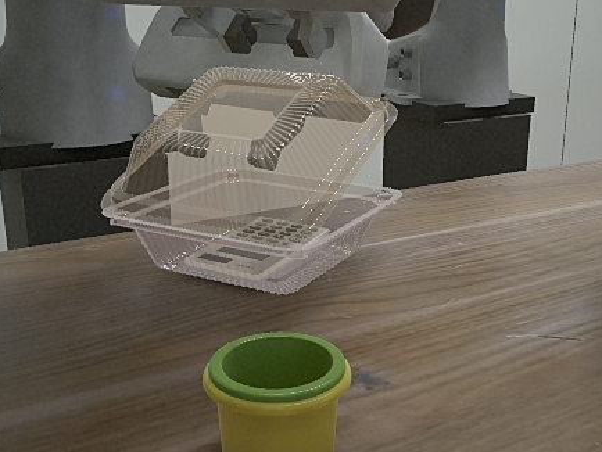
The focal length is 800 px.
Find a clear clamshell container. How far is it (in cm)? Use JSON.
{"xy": [217, 169], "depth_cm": 42.9}
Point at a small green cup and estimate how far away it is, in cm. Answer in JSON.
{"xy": [267, 372], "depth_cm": 31.8}
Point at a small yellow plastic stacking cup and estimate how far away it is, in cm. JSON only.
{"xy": [275, 447], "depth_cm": 28.2}
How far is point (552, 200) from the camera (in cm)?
65.4
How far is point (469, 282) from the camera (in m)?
0.48
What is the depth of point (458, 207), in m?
0.63
